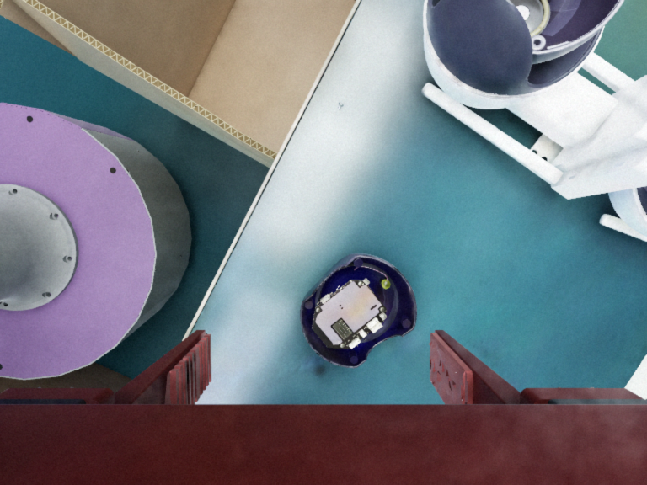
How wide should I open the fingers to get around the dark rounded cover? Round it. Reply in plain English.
About 0.11 m, judging by the image.
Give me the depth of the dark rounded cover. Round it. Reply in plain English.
Depth: 0.37 m.
